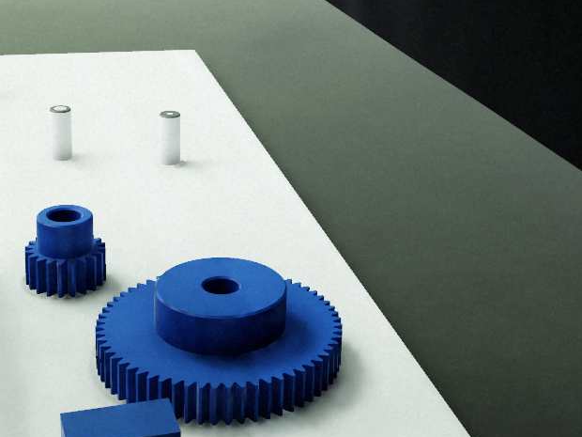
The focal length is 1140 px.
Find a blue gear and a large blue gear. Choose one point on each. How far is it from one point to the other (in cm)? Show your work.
Blue gear: pixel (68, 241), depth ≈ 31.6 cm
Large blue gear: pixel (187, 356), depth ≈ 27.3 cm
Difference in the image plane ≈ 4.7 cm
Depth difference = 31.6 − 27.3 = 4.3 cm
Straight-line distance = √(difference in the image plane² + depth difference²) = √(4.7² + 4.3²) = 6.4 cm
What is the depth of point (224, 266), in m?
0.296
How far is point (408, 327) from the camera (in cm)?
32.7
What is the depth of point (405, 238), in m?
0.385
